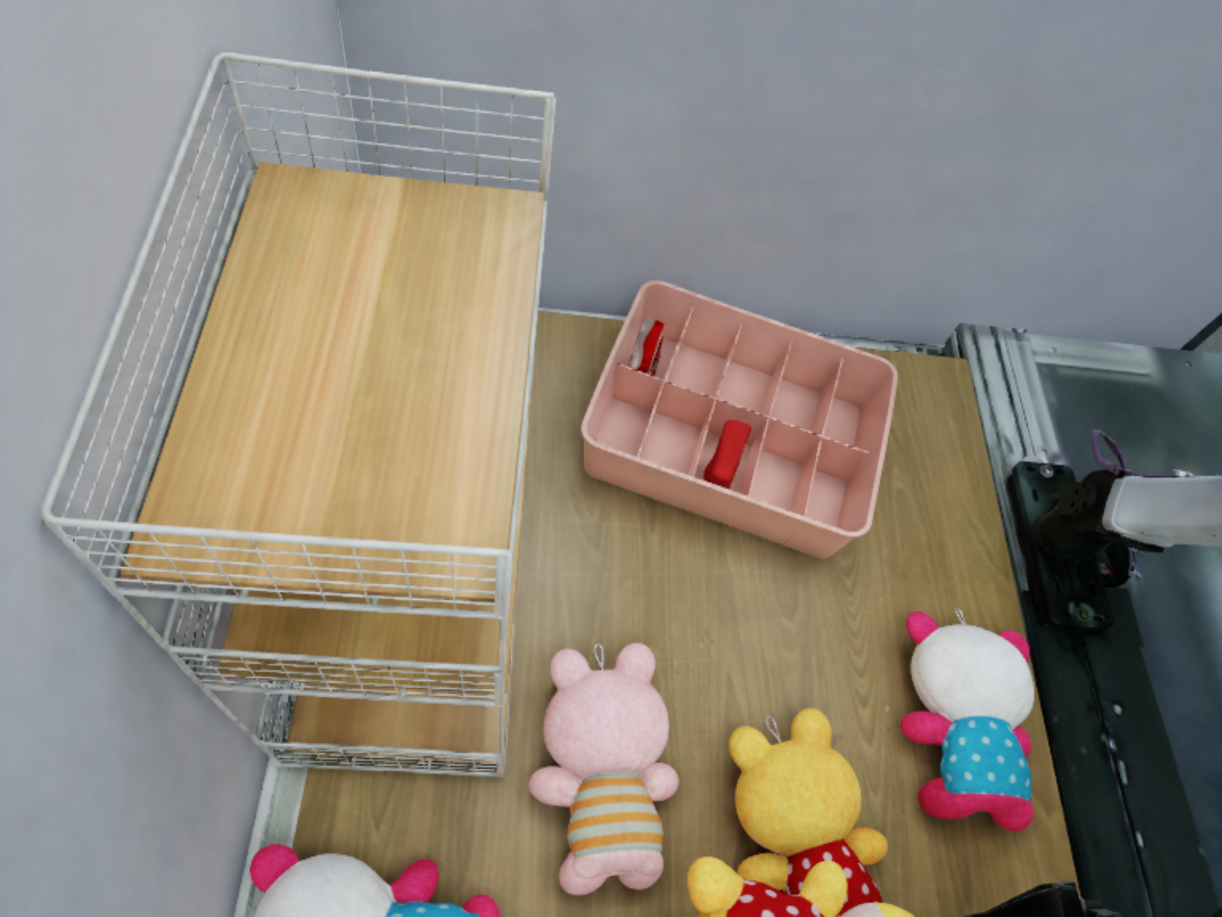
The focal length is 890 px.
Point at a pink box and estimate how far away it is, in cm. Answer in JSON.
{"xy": [809, 384], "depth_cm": 106.3}
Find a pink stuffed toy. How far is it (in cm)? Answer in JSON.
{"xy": [613, 807], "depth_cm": 73.5}
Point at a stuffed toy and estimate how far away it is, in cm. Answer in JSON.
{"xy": [982, 731], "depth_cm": 81.0}
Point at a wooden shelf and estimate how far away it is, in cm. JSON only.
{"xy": [357, 507], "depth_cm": 46.0}
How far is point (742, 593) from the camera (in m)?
0.924
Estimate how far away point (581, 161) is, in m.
0.933
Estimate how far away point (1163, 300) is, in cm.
110.5
